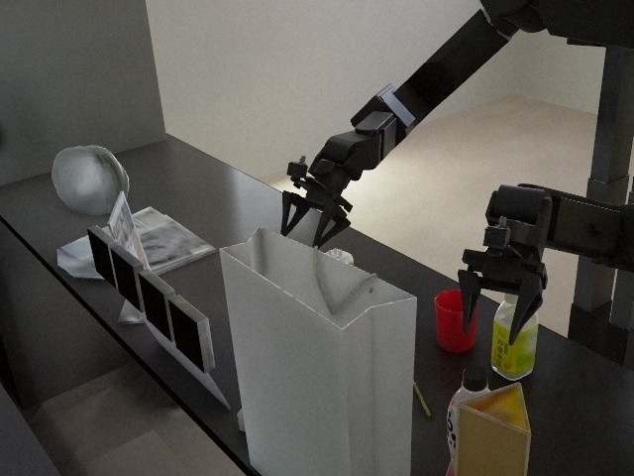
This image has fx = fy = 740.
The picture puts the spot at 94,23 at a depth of 2.11 meters.
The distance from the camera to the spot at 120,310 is 1.47 meters.
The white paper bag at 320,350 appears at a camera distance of 0.80 meters.
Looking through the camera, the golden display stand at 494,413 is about 0.83 meters away.
